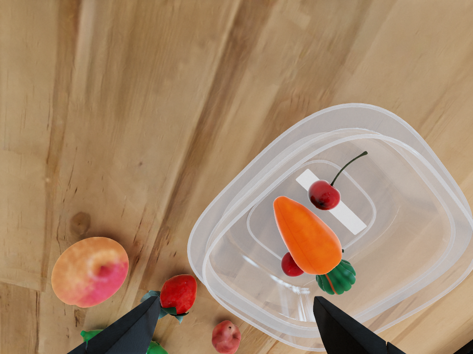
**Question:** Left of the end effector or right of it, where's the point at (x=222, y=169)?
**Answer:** left

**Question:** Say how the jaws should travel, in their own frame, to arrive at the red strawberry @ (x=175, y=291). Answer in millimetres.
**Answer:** left by 55, down by 63, forward by 72

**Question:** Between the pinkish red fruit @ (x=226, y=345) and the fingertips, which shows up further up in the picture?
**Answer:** The fingertips

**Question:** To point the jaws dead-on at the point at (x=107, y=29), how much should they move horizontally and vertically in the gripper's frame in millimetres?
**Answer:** left by 82, up by 142

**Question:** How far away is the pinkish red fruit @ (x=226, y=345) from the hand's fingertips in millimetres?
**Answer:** 161

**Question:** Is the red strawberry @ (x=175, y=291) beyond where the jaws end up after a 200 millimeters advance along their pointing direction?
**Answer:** No

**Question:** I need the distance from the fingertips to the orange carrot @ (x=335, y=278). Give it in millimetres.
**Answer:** 106

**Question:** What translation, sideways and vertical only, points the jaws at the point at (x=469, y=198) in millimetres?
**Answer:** right by 206, up by 18

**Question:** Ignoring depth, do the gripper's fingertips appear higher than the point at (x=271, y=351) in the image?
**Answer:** Yes

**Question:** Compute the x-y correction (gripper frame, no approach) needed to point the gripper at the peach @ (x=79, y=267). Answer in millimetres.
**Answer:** left by 115, down by 18

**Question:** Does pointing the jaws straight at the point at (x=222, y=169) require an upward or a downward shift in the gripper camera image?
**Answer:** up

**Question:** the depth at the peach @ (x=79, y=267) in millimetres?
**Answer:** 160

